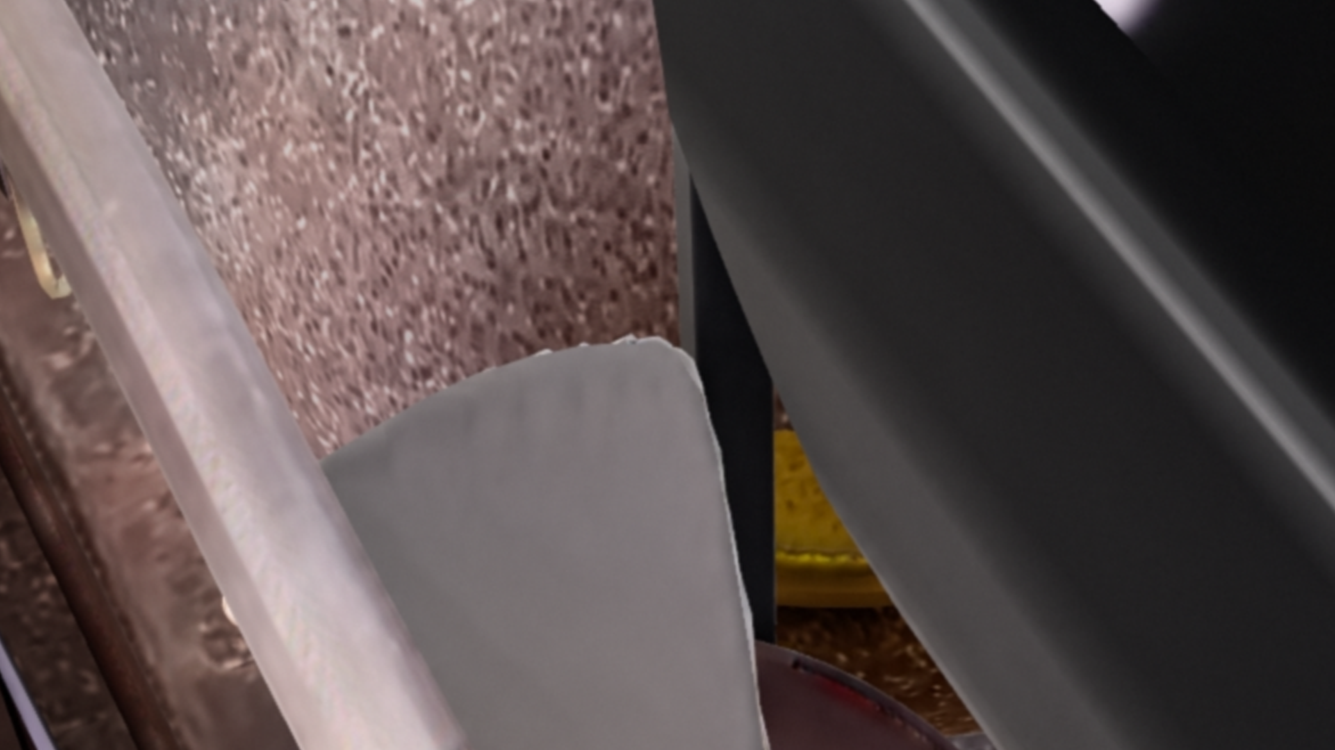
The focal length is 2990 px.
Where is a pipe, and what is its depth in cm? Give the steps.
Position in the image: (131, 273)
Endpoints: (194, 536), (320, 467)
Size in pixels = √((320 − 194)² + (536 − 467)²) = 144 px
Real size ≈ 2.4 cm
Distance = focal length × real size ÷ size in pixels = 2990 × 2.4 ÷ 144 = 49.8 cm
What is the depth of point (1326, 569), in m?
0.372
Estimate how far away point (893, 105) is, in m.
0.436
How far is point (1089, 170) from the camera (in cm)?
36.3
